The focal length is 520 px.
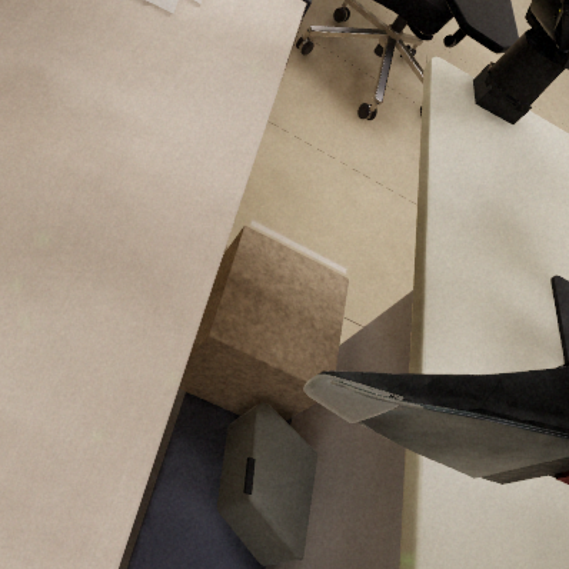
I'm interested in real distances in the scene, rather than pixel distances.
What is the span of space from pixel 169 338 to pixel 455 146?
1.318 feet

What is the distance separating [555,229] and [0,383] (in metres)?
0.536

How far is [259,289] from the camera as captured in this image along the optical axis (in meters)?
0.823

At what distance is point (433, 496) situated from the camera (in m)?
0.327

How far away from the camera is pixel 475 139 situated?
594 mm

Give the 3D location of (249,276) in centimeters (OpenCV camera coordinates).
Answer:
(-6.0, -1.1, 82.6)

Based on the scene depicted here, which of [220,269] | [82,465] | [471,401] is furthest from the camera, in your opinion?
[220,269]

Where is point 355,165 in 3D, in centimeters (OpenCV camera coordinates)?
(22.6, -39.9, 181.3)

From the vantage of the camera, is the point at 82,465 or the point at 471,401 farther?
the point at 82,465

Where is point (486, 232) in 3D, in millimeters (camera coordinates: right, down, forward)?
(182, -47, 508)

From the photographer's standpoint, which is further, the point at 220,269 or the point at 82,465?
the point at 220,269

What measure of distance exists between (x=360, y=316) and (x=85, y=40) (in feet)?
3.835

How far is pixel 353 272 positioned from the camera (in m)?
1.539

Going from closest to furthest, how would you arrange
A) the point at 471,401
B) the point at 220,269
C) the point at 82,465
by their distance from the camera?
the point at 471,401
the point at 82,465
the point at 220,269

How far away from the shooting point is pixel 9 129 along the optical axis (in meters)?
0.309

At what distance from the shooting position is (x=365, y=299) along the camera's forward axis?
1505 millimetres

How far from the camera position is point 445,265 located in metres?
0.453

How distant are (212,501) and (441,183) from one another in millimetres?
595

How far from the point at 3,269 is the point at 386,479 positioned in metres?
0.521

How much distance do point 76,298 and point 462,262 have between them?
326 mm

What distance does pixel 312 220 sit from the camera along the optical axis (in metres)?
1.565

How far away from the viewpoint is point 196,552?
76.6cm

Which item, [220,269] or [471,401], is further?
[220,269]
